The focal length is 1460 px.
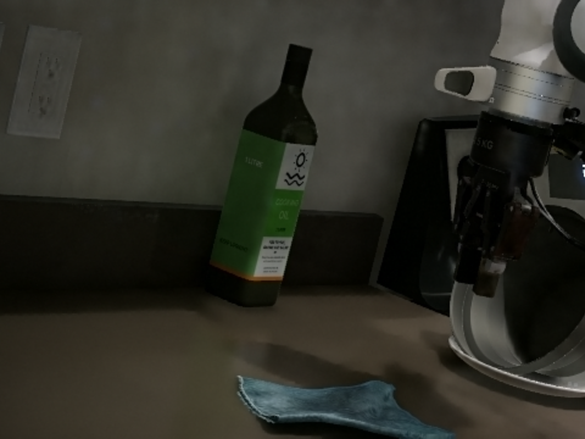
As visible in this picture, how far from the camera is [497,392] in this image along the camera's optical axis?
168.0cm

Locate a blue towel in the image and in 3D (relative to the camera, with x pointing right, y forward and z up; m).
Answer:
(383, 418), at (0.090, 1.444, -0.198)

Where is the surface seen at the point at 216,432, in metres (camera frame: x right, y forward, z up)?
(-0.067, 1.289, -0.188)

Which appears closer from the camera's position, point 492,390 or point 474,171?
point 492,390

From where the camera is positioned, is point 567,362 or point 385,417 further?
point 567,362

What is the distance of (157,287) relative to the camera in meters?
1.777

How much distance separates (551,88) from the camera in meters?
1.383

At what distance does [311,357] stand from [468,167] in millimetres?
544

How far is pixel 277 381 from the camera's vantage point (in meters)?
1.499

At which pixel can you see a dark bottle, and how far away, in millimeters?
[273, 145], 1749 millimeters

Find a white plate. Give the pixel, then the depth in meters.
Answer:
[575, 383], 1.775 meters

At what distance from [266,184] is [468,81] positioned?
0.406 m

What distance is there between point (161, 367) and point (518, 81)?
0.448 m

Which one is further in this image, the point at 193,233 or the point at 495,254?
the point at 193,233

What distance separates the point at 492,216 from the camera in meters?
1.417

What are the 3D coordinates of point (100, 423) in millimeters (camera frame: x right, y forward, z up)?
(-162, 1237, -173)

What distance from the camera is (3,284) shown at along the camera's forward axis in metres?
1.587

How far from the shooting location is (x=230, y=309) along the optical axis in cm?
176.1

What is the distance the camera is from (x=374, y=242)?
2.104 metres

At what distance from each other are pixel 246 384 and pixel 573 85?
43.1cm
